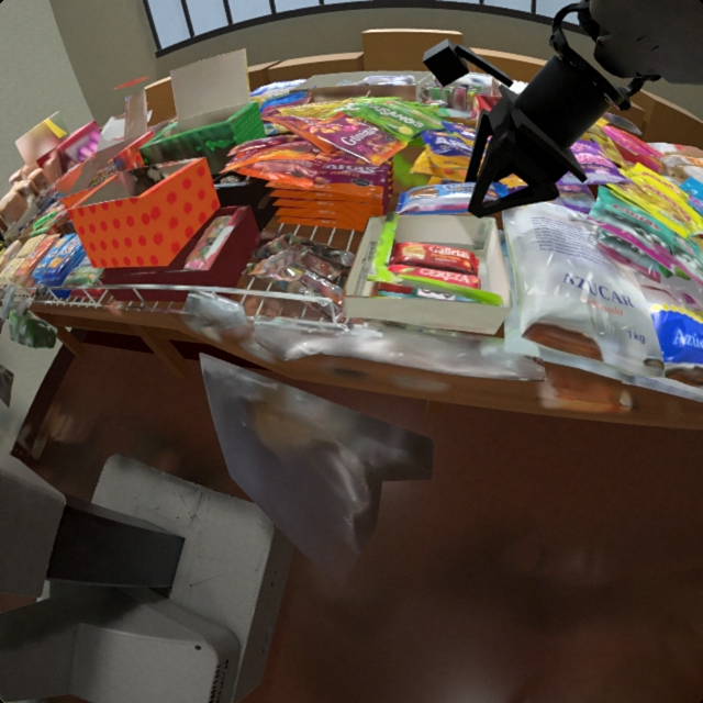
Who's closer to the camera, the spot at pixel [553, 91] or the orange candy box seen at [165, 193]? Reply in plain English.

Depth-wise, of the spot at pixel [553, 91] and the orange candy box seen at [165, 193], the nearer is the spot at pixel [553, 91].

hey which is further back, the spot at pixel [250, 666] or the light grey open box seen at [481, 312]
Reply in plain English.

Comparing how far the spot at pixel [250, 666] and the light grey open box seen at [481, 312] are from the camera, the farther is the spot at pixel [250, 666].

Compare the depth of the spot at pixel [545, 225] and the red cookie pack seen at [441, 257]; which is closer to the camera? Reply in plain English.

Checking the spot at pixel [545, 225] against the red cookie pack seen at [441, 257], the one with less depth is the spot at pixel [545, 225].

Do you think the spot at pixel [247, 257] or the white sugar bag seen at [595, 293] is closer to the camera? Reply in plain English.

Of the white sugar bag seen at [595, 293] and the spot at pixel [247, 257], the one nearer the lens is the white sugar bag seen at [595, 293].

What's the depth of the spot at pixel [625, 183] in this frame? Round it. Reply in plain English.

The spot at pixel [625, 183] sits 12 in from the camera.

